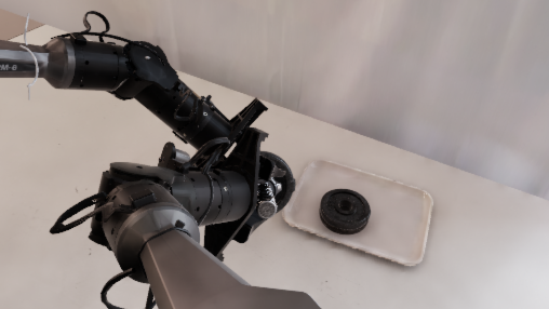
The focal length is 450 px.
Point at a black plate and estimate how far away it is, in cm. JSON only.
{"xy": [332, 200], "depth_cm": 82.7}
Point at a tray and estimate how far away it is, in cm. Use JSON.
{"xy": [398, 241], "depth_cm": 80.1}
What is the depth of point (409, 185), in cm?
90.2
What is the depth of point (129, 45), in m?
0.54
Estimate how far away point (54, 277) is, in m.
0.69
